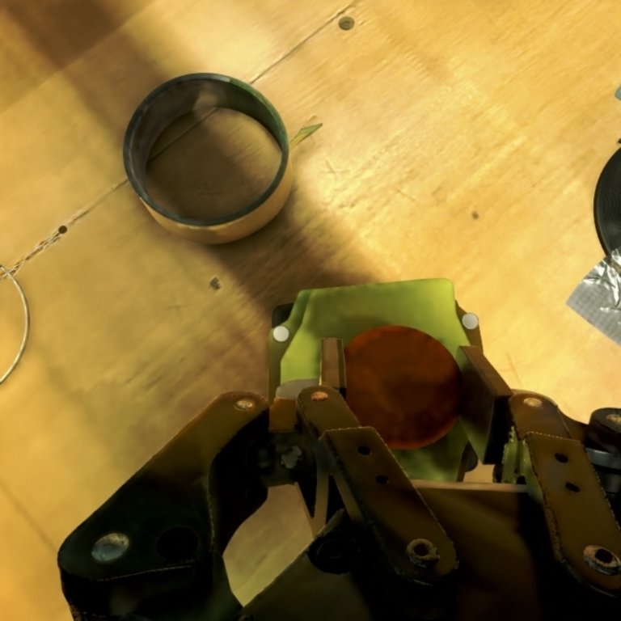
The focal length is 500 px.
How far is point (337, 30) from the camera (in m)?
0.285
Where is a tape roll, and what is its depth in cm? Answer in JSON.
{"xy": [195, 89], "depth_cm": 25.9}
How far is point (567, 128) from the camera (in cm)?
27.6
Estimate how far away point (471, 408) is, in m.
0.152
